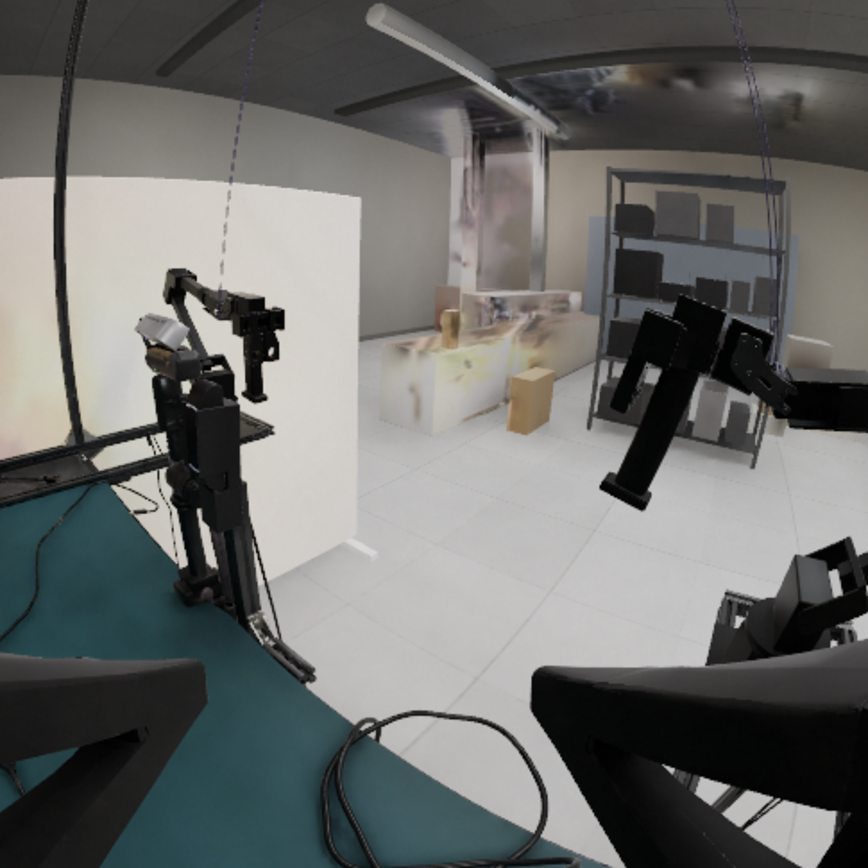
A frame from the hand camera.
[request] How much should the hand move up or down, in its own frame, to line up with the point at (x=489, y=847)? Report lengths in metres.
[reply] 0.238 metres down
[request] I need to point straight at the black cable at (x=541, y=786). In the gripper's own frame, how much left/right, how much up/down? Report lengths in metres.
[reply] 0.125 metres to the right, 0.228 metres down
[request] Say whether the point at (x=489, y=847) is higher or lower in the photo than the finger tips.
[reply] lower
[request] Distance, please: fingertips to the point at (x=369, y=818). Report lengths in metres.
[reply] 0.285 metres
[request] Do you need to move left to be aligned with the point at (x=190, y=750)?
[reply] yep
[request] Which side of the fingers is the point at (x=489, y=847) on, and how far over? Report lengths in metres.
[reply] 0.076 metres to the right
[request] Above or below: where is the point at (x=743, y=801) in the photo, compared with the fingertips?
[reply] below
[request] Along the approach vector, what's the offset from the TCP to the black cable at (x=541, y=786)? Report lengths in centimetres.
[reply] 19.6 centimetres
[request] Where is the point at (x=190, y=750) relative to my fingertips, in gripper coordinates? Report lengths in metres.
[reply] 0.144 metres to the left, 0.208 metres down, 0.213 metres forward
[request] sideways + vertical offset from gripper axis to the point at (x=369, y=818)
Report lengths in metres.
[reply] 0.004 metres to the left, 0.226 metres down
